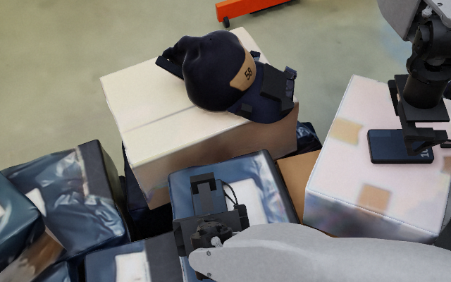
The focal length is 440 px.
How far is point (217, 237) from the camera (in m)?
0.59
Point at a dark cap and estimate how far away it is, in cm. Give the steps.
Position in the image: (240, 73)
Edge pixels: (174, 45), (288, 114)
Span in the image = √((288 - 174)² + (114 - 45)²) = 133 px
Actual span ≈ 29.3 cm
Distance = focal length × actual span / span in the image = 440 × 29.3 / 133 = 96.9 cm
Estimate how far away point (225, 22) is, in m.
2.21
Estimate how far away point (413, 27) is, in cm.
67.6
